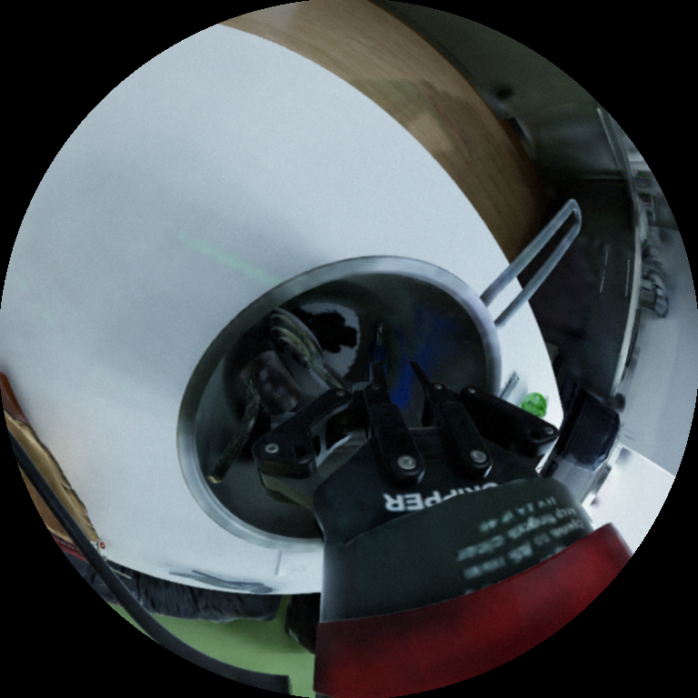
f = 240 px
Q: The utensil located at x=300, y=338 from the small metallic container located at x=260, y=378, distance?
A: 4.4 centimeters
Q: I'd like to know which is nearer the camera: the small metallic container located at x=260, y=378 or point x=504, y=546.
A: Point x=504, y=546
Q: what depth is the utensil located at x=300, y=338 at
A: 17.5 centimeters
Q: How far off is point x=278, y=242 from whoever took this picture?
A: 15.6 centimeters
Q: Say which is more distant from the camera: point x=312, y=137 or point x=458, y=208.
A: Point x=458, y=208
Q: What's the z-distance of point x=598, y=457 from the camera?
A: 67.9 centimeters
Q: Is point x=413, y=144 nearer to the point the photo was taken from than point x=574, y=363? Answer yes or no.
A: Yes
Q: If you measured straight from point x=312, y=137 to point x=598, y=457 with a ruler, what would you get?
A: 161.2 centimeters
